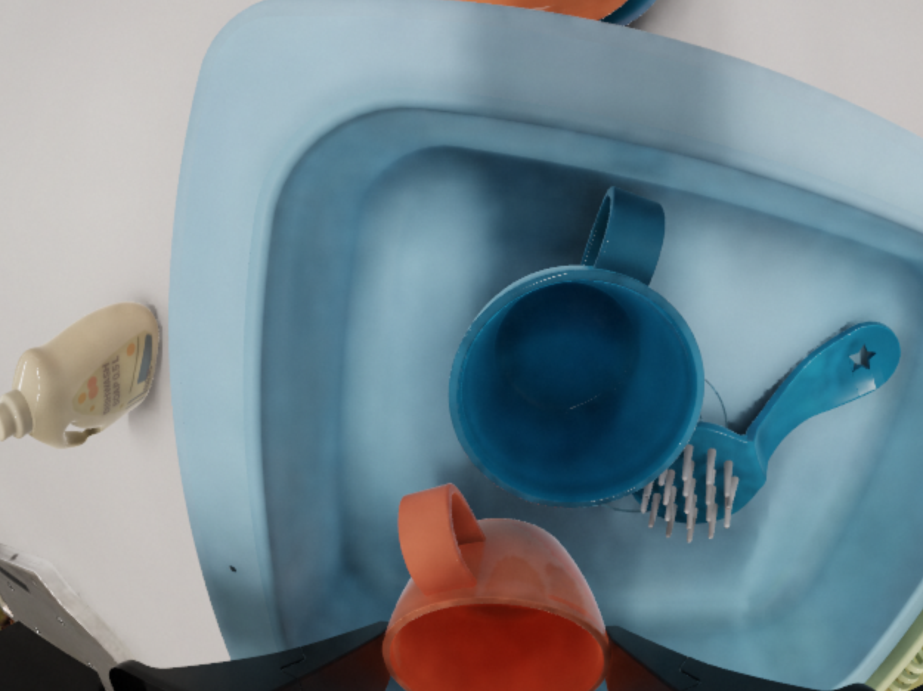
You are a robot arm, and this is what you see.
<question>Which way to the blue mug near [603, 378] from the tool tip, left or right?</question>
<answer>Right</answer>
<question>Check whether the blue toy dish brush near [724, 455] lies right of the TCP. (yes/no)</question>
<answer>Yes</answer>
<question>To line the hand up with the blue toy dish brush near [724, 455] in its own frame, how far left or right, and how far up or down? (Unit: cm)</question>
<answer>6.6 cm right and 4.8 cm up</answer>
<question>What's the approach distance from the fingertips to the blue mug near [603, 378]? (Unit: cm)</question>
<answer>2.9 cm</answer>
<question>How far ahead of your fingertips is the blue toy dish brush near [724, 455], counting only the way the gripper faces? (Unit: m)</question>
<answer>0.018 m</answer>
